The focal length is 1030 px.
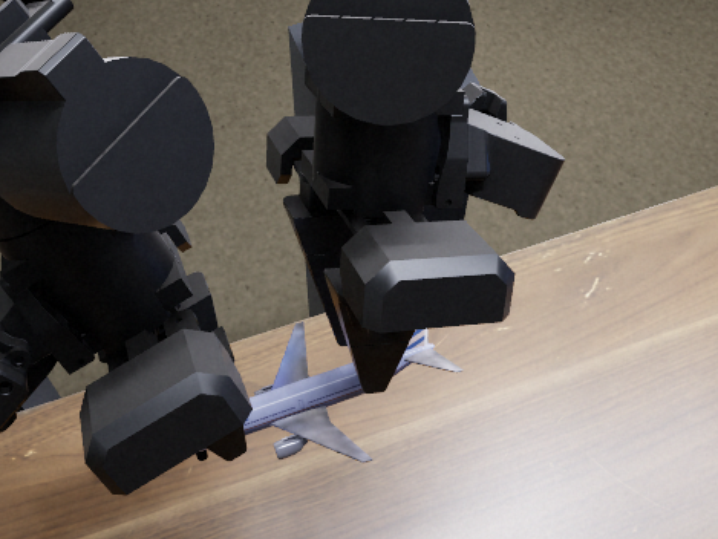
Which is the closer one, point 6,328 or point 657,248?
point 6,328

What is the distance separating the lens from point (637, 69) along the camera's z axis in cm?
205.4

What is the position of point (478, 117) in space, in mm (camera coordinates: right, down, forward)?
(55, -70, 475)

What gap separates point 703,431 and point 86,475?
458mm

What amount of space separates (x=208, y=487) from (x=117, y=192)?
45.4cm

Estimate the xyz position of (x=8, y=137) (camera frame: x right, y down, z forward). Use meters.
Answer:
(-0.115, -0.044, 0.343)

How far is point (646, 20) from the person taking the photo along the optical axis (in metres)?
2.117

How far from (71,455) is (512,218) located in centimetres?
124.9

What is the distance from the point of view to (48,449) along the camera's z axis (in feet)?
2.491

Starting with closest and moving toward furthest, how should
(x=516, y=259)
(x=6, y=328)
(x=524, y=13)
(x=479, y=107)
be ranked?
(x=6, y=328)
(x=479, y=107)
(x=516, y=259)
(x=524, y=13)

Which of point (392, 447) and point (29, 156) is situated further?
point (392, 447)

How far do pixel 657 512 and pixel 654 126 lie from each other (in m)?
1.374

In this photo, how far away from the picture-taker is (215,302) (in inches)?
70.63

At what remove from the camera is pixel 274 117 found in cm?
198.7

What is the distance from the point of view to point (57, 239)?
404 millimetres

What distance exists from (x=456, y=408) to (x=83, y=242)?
0.428 m

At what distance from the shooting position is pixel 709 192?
34.39 inches

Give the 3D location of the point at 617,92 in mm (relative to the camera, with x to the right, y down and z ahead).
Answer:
(511, -349, 2025)

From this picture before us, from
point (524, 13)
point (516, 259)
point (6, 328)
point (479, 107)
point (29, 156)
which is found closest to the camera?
point (29, 156)

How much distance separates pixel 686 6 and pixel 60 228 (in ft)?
6.503

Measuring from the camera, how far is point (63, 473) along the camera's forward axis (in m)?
0.750

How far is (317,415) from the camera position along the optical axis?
49.6 centimetres

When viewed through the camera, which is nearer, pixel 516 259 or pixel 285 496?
pixel 285 496
